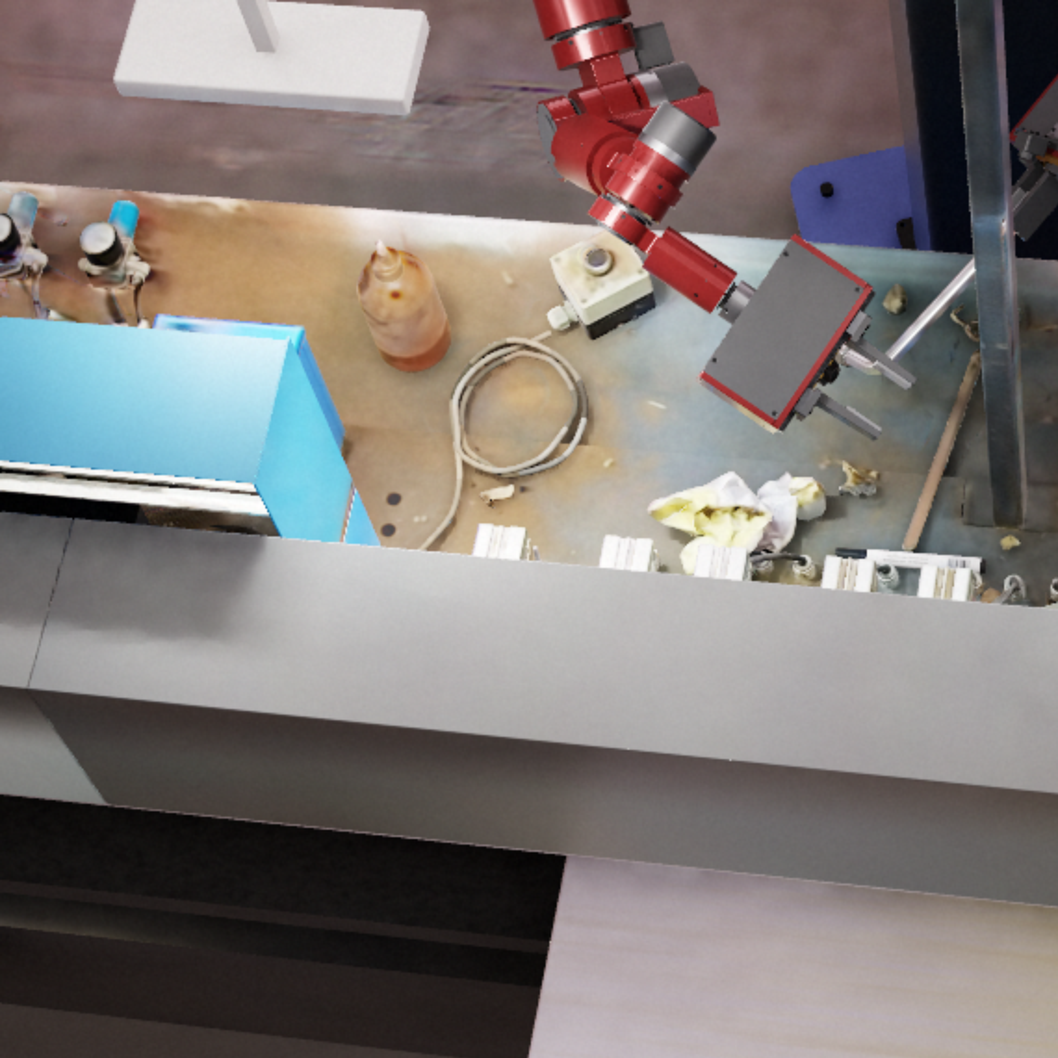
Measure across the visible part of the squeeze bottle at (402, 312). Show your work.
Real size ≈ 7.3 cm
Opposite edges: (369, 324), (439, 299)
Apparent size = √((439 − 369)² + (324 − 299)²) = 74 px
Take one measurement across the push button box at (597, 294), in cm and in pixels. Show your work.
Real size ≈ 9.0 cm
Opposite edges: (573, 246), (614, 328)
Apparent size = √((614 − 573)² + (328 − 246)²) = 92 px
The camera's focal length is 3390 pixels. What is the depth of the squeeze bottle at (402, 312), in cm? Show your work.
Depth = focal length × real size ÷ apparent size = 3390 × 7.3 ÷ 74 = 334.4 cm
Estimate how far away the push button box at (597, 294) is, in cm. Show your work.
Depth = focal length × real size ÷ apparent size = 3390 × 9.0 ÷ 92 = 331.6 cm
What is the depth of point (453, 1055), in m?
3.10
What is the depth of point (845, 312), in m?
2.92
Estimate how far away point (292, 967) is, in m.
2.95
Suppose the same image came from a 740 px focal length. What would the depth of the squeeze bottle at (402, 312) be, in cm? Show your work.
Depth = focal length × real size ÷ apparent size = 740 × 7.3 ÷ 74 = 73.0 cm
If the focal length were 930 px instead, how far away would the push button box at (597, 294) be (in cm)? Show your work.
Depth = focal length × real size ÷ apparent size = 930 × 9.0 ÷ 92 = 91.0 cm
